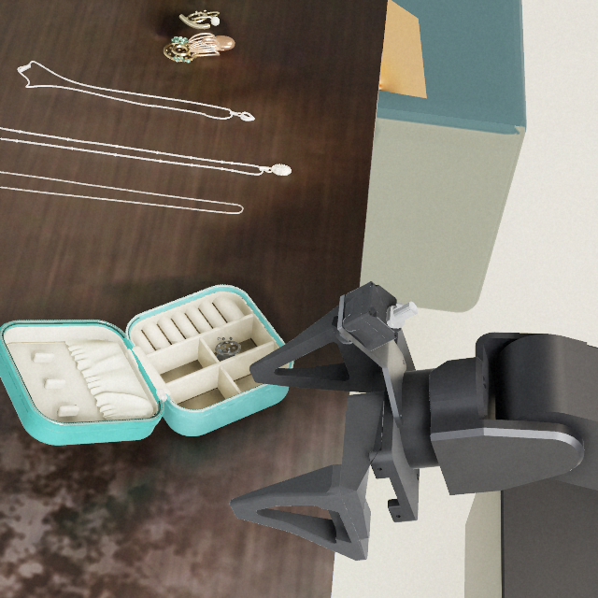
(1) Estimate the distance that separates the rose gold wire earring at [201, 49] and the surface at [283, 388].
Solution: 38.3 cm
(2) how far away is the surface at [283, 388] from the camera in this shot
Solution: 97.6 cm
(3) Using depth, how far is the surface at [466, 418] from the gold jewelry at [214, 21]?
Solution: 58.5 cm
